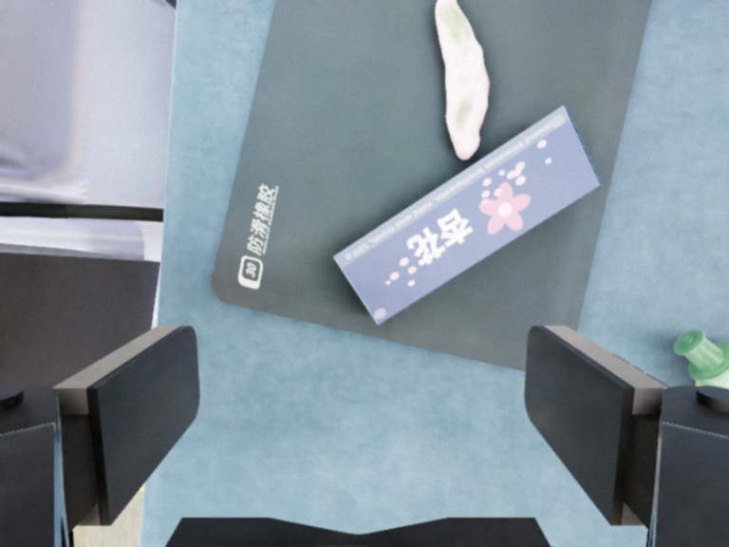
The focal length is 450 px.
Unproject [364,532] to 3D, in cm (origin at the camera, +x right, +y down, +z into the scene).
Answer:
(0.0, 17.7, 30.6)

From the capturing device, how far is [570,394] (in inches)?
3.18

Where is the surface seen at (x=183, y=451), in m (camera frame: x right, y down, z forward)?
(-0.125, 0.123, 0.308)

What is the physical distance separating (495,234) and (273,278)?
0.484 feet

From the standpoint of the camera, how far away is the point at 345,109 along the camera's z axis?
0.304m

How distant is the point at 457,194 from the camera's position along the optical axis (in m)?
0.264

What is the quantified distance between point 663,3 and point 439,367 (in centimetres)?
29.0

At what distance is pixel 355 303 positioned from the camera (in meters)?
0.304

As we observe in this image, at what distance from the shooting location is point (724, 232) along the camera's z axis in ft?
0.989

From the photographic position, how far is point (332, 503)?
0.306 m

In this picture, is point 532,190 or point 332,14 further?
point 332,14

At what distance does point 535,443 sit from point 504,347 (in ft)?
0.229

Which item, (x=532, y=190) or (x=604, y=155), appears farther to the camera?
(x=604, y=155)

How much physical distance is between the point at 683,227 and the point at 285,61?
11.55 inches

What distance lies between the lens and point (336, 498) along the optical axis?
30.6 cm

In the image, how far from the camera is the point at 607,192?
30.1 centimetres

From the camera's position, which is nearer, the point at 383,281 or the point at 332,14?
the point at 383,281
